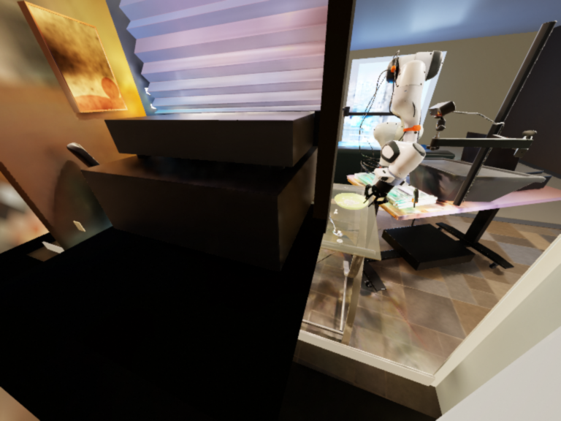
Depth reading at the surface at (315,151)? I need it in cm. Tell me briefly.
About 47.9 centimetres from the camera.
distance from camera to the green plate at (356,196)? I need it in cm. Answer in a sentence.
The depth is 114.5 centimetres.
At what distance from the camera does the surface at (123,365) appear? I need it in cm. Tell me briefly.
About 23.6 centimetres from the camera.
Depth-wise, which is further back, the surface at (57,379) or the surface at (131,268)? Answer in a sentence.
The surface at (57,379) is the more distant one.
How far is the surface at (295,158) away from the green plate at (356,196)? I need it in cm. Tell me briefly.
~93.0 centimetres
